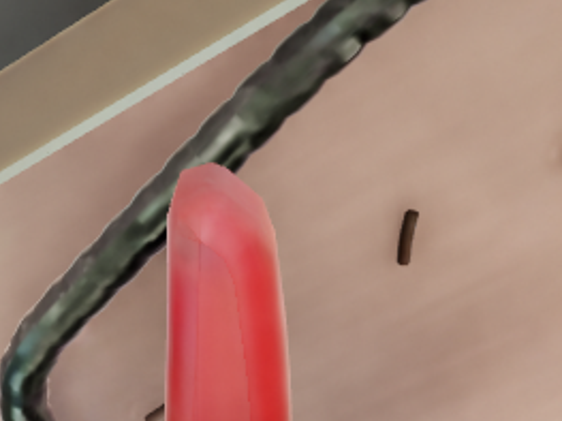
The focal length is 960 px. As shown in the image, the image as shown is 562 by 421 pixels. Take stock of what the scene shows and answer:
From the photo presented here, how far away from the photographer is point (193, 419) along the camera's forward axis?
0.466ft

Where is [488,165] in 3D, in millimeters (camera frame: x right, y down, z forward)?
(44, -9, 210)

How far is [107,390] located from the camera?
0.23 meters

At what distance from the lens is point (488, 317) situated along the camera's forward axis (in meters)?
0.23

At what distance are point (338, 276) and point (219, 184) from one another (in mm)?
92

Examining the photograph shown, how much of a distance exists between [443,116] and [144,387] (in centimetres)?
9.7

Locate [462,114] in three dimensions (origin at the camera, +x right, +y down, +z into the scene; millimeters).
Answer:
(38, -20, 205)

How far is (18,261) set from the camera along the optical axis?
219mm

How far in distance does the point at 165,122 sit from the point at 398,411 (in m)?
0.09

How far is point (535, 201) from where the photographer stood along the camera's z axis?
0.21m

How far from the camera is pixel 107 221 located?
0.705 feet

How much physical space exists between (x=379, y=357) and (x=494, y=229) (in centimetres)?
4.2

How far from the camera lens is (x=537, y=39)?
0.20 meters

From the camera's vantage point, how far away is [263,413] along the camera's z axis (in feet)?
0.47

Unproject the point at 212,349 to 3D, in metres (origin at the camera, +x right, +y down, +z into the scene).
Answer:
(-0.010, 0.020, 0.137)

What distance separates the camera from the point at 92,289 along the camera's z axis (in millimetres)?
206
